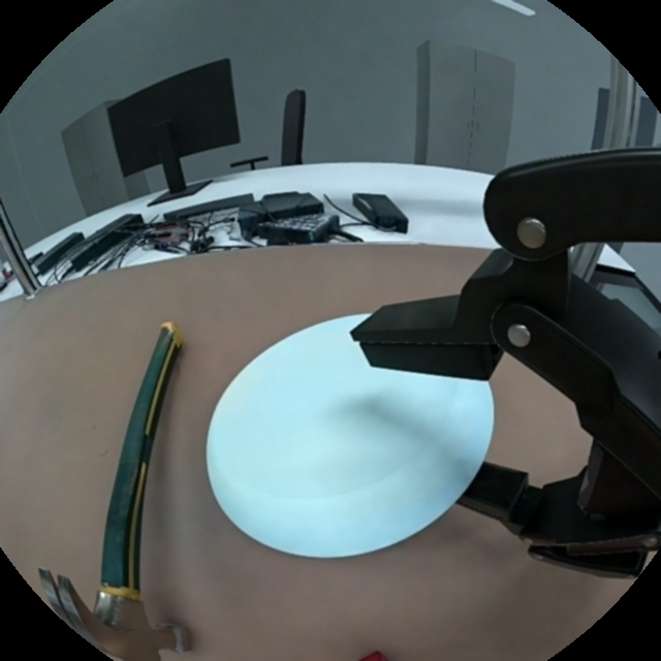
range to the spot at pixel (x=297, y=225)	41.0 centimetres
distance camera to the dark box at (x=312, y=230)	39.2 centimetres
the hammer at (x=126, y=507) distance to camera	9.7 centimetres
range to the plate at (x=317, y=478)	9.8 centimetres
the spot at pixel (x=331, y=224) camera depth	41.9 centimetres
